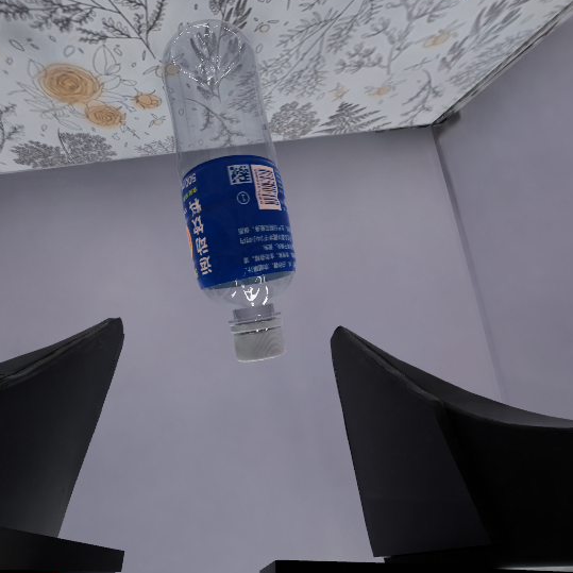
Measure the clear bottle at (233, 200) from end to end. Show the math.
Real span ≈ 18.2 cm
Opposite edges: (199, 20), (258, 331)
Span in the image = √((258 − 199)² + (331 − 20)²) = 317 px
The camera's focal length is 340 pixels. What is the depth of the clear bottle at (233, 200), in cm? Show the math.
Depth = focal length × real span / span in the image = 340 × 18.2 / 317 = 19.5 cm
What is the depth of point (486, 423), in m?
0.06
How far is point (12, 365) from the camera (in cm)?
8.9
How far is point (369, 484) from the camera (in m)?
0.11
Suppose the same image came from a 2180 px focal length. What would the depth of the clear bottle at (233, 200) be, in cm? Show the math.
Depth = focal length × real span / span in the image = 2180 × 18.2 / 317 = 125.2 cm
